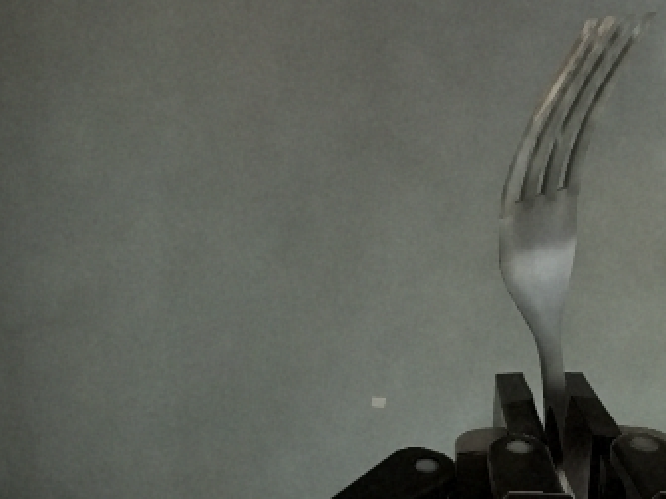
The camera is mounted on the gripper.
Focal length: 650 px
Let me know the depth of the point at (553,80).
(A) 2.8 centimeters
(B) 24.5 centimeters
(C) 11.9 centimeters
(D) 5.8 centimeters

C

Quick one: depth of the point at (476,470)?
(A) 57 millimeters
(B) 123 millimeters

B

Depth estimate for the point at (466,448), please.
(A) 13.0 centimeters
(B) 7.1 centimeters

A

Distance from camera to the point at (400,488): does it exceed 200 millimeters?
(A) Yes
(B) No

B

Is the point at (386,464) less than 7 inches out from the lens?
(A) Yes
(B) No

A

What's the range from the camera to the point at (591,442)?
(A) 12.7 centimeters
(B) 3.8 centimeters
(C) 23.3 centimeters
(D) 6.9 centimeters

A

